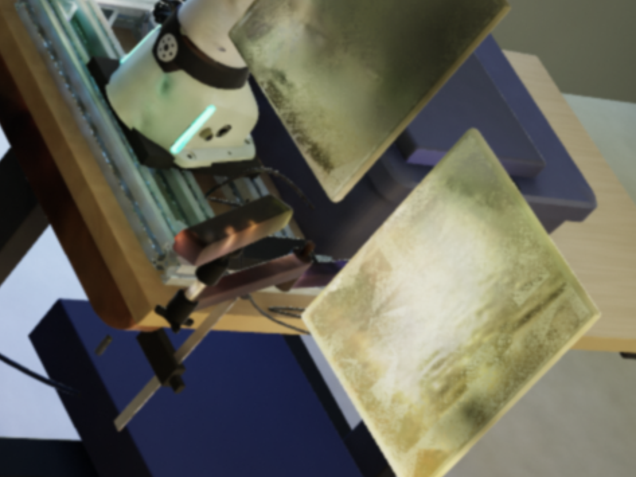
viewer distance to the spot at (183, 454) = 4.06 m
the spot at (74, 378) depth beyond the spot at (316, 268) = 1.05 m
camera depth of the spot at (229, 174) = 3.47 m
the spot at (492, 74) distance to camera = 3.79 m
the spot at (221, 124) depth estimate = 3.41 m
